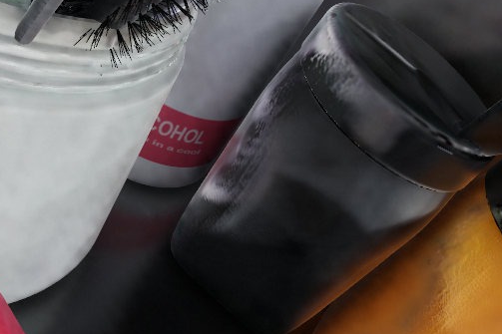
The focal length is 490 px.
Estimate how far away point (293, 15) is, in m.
0.226
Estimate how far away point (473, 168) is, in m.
0.189
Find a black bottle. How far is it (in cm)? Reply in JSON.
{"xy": [310, 187], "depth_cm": 18.6}
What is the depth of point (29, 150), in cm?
13.3
